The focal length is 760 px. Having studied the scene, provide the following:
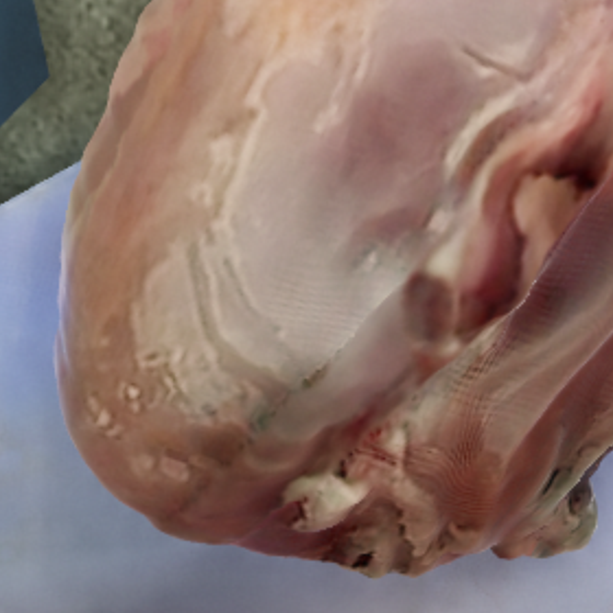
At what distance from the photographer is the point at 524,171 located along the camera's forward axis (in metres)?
0.087

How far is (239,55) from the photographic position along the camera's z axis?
7.4 cm

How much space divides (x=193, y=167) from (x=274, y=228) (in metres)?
0.010

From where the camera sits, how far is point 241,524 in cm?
10.4

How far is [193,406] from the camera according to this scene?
3.63 inches

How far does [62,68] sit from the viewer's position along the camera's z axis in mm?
113

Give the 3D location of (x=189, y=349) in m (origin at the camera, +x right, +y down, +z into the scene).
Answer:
(-0.012, 0.004, 0.088)

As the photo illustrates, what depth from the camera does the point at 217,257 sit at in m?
0.082

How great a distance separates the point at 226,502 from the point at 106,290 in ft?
0.101

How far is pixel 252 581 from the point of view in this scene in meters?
0.146

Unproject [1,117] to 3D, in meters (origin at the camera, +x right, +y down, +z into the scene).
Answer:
(-0.035, -0.022, 0.089)

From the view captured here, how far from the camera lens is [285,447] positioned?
95mm

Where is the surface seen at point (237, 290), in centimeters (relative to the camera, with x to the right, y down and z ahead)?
(-0.7, -0.2, 8.4)

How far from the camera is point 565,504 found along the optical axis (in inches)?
5.14

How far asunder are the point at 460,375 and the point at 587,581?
7.6 cm
